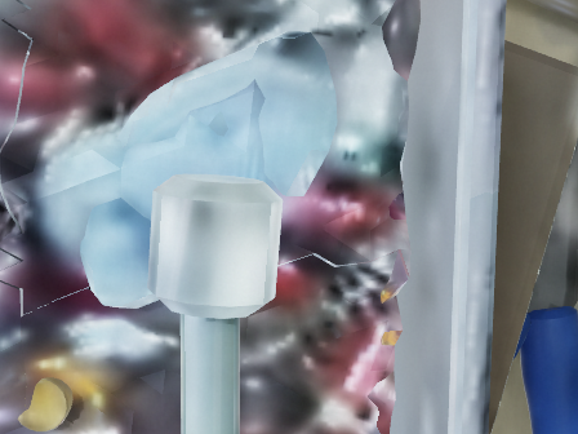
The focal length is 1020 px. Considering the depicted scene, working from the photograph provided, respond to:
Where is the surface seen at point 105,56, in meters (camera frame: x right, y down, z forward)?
(-0.021, -0.019, 0.117)

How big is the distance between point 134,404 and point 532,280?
109 mm

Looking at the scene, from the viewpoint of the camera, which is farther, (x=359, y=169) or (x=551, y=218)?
(x=551, y=218)

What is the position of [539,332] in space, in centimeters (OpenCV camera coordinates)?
(5.6, 2.6, 22.9)

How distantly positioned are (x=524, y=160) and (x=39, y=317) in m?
0.126

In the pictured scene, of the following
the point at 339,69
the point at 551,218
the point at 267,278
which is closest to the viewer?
the point at 267,278

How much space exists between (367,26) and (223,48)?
0.017 meters

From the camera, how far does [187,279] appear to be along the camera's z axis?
0.081m

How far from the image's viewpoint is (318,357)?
127 mm

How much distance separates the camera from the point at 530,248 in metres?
0.209

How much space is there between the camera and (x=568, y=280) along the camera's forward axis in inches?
9.12

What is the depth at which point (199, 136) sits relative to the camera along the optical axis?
0.106 metres

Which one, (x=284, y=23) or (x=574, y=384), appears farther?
(x=574, y=384)

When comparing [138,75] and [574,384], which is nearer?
[138,75]

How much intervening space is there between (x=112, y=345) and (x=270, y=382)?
2.2 cm

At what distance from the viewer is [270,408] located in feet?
0.437

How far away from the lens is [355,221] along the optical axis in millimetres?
122

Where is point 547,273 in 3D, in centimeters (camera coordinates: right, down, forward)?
(5.8, 1.3, 23.1)

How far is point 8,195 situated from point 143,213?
1.5cm

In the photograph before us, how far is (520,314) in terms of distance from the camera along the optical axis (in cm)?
20.8

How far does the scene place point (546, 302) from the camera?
23.2 cm

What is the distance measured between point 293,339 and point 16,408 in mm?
35

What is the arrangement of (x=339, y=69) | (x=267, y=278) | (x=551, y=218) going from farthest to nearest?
(x=551, y=218), (x=339, y=69), (x=267, y=278)
